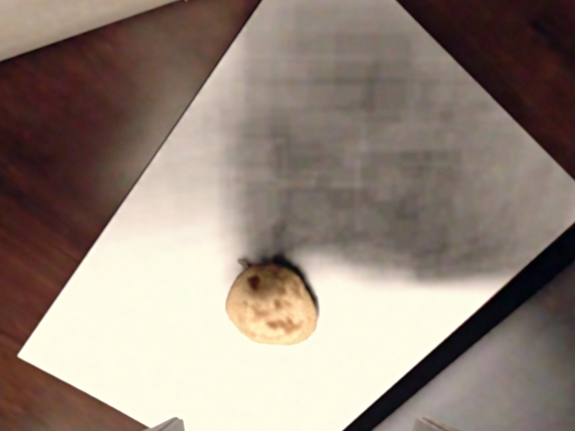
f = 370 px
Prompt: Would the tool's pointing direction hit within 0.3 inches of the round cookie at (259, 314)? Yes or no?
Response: no

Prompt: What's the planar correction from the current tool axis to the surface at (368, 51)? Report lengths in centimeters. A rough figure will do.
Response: 3 centimeters to the right; 9 centimeters up

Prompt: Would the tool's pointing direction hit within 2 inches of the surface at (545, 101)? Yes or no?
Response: no

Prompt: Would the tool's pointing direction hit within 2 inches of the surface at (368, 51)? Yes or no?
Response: no

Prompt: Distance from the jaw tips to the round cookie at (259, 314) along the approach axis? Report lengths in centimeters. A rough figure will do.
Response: 6 centimeters

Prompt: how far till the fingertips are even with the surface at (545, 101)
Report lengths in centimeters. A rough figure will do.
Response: 8 centimeters

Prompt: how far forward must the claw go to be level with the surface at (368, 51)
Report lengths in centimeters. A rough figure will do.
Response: 8 centimeters

